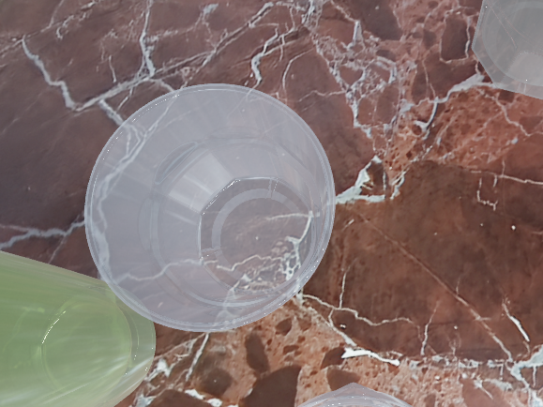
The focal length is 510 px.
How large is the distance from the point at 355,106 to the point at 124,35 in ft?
0.44

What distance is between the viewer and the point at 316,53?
27.3cm

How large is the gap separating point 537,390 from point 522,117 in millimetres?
134

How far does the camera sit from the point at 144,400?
0.25m

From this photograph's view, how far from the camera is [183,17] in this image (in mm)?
290

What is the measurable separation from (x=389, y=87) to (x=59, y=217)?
18.4cm

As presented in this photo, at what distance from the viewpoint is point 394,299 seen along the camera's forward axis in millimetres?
242

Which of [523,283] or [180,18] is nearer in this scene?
[523,283]

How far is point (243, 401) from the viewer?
0.804ft

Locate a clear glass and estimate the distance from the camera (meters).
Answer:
(255, 209), 0.253 meters

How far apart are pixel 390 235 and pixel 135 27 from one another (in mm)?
181

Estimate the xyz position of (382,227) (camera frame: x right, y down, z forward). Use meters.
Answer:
(0.056, 0.012, 0.250)

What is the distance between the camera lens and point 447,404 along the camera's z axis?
22.8 centimetres

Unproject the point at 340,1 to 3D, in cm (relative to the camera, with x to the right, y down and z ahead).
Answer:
(3.9, -11.1, 27.7)

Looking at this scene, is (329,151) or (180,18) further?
(180,18)

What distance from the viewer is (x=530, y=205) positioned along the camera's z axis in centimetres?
23.9

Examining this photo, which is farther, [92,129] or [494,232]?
[92,129]

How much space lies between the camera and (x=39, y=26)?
302mm
